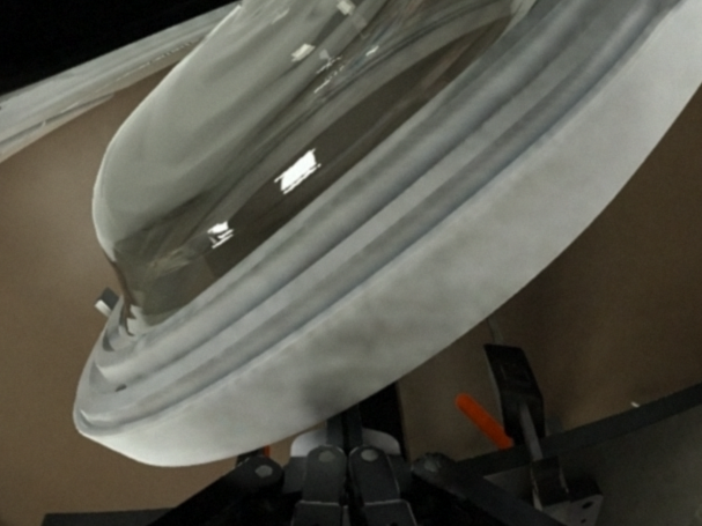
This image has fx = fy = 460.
Which of these is closer to the viewer: the point at <590, 426> or the point at <560, 356>?
The point at <590, 426>.
From where this photo was taken, how far away is the point at <589, 5>?
~14.3 centimeters.
Distance, the point at <589, 5> to the point at <590, 426>?
~24.0 centimeters.
If you stretched a string from the point at <560, 356> straight to the point at <325, 231>, how long would it be?
~128.6 centimeters.
Work out whether the point at <620, 387> or the point at <325, 231> is the more distant one.
The point at <620, 387>.
How far apart are the point at <527, 176> and the point at <620, 387> in real space, point to point?
~154.0 centimeters.
